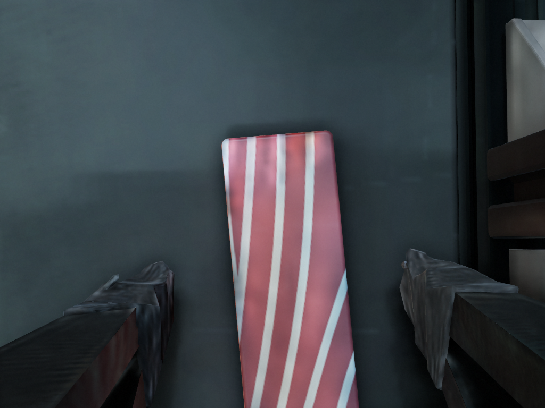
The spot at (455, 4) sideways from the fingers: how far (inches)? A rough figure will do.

Right by 2 inches.

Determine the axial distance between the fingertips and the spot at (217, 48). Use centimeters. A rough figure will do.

4 centimeters.

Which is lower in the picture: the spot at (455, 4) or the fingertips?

The fingertips.

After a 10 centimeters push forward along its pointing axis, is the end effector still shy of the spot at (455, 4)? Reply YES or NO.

NO.

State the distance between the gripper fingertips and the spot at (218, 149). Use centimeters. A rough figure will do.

4 centimeters.

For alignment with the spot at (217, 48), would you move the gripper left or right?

Left.

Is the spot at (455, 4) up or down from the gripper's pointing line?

Up.

